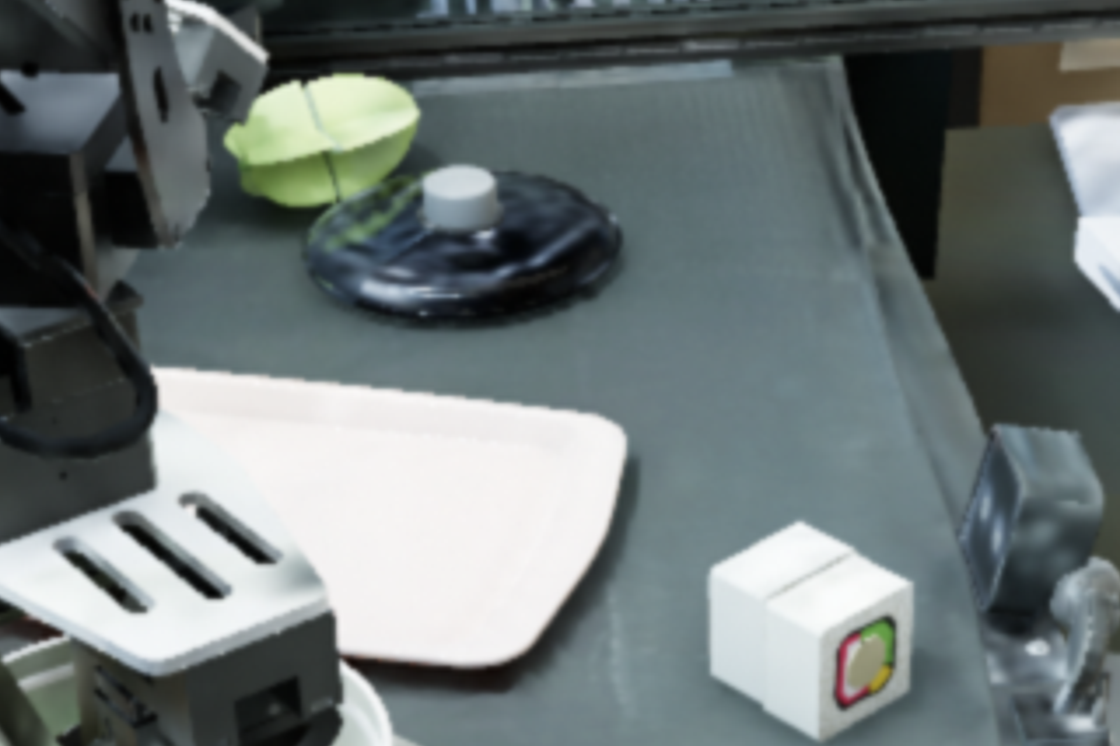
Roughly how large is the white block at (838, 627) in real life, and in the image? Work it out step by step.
Actual size: about 4.7 cm
Edge pixels: (838, 563), (838, 731)
Apparent size = 731 - 563 = 168 px
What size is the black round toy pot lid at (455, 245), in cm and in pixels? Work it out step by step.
Actual size: about 11.6 cm
Edge pixels: (301, 245), (623, 245)
Apparent size = 623 - 301 = 322 px
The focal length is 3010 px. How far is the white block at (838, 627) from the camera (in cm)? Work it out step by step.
Depth = focal length * actual size / apparent size = 3010 * 4.7 / 168 = 84.2 cm
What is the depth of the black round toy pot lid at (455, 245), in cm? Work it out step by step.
Depth = focal length * actual size / apparent size = 3010 * 11.6 / 322 = 108.4 cm
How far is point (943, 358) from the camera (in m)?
1.02
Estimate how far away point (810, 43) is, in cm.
123.1
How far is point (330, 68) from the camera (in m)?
1.23
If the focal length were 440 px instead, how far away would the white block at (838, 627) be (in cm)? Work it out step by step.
Depth = focal length * actual size / apparent size = 440 * 4.7 / 168 = 12.3 cm
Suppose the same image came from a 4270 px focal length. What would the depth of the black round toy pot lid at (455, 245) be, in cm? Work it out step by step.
Depth = focal length * actual size / apparent size = 4270 * 11.6 / 322 = 153.8 cm
